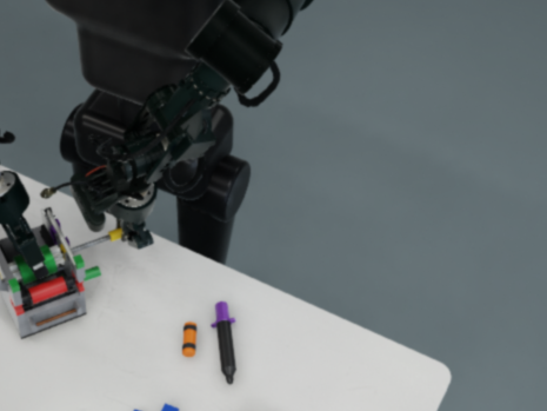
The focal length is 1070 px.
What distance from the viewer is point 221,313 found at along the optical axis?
176.0 cm

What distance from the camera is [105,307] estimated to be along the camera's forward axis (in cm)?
177.6

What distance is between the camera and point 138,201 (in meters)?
1.611

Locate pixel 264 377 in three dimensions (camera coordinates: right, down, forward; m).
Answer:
(-0.015, 0.275, 1.718)

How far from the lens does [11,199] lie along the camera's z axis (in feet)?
5.239

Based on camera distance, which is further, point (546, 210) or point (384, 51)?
point (384, 51)

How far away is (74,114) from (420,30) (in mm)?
1655

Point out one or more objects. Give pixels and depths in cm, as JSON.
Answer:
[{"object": "black cylinder", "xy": [224, 313], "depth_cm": 176.0}, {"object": "red roller", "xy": [52, 285], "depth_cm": 168.6}]

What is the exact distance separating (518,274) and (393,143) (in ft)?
1.771

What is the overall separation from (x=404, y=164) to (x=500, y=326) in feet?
1.878

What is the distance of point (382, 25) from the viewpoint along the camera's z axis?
11.218 ft

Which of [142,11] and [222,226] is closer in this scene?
[142,11]

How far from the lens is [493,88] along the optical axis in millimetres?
3276

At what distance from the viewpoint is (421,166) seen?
305.0 cm

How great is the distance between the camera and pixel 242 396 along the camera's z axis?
1694 mm

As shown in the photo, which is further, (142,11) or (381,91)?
(381,91)

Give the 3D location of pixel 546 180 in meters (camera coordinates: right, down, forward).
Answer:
(0.776, -0.070, 3.055)

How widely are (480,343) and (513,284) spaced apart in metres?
0.216
